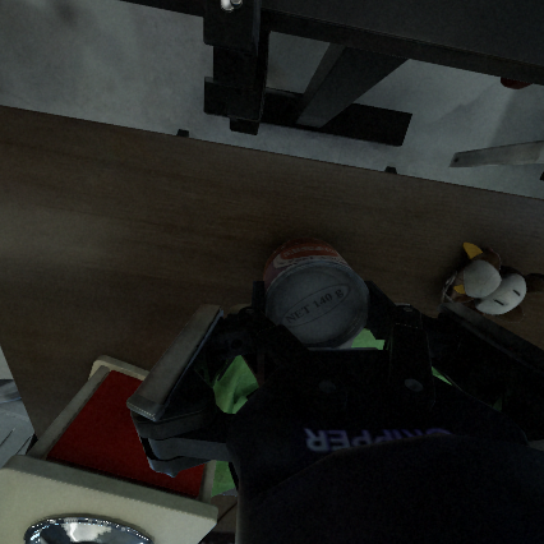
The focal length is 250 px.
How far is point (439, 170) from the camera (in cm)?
80.9
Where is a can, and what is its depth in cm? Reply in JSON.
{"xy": [290, 254], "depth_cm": 15.7}
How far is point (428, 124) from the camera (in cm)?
75.4
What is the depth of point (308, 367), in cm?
7.9
